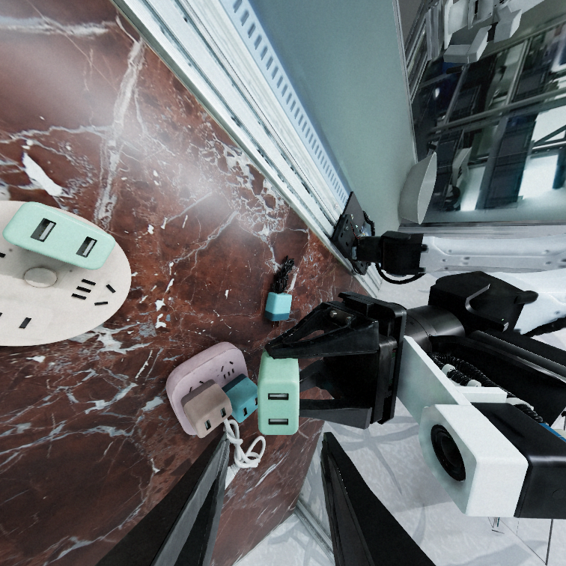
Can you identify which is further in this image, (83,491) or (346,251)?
(346,251)

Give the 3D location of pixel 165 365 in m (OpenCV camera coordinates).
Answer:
(-0.143, 0.100, 0.235)

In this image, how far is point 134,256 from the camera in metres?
0.195

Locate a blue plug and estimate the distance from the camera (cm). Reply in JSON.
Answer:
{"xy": [279, 308], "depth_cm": 32.0}

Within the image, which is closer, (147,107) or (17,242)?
(17,242)

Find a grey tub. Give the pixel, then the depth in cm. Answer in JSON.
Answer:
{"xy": [423, 177], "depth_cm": 64.7}

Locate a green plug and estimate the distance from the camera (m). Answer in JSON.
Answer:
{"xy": [285, 415], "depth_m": 0.117}

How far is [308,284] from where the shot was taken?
0.410 metres

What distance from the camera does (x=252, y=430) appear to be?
1.212 feet

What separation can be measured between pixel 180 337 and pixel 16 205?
171 millimetres

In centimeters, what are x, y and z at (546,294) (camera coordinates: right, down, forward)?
(26.9, 1.1, 19.3)

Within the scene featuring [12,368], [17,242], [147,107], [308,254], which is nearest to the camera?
[17,242]

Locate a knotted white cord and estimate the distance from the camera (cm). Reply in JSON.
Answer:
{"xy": [239, 457], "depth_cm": 32.1}

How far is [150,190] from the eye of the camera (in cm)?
19.4

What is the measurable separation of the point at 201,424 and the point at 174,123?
1.015 ft

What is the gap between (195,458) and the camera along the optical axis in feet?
0.952

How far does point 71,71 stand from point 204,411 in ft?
1.024

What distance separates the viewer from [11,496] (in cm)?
16.6

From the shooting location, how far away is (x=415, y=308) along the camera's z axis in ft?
0.696

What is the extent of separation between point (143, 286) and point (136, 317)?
0.034 metres

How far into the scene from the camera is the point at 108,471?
0.213m

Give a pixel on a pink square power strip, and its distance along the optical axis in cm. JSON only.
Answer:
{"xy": [215, 361], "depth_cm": 24.7}
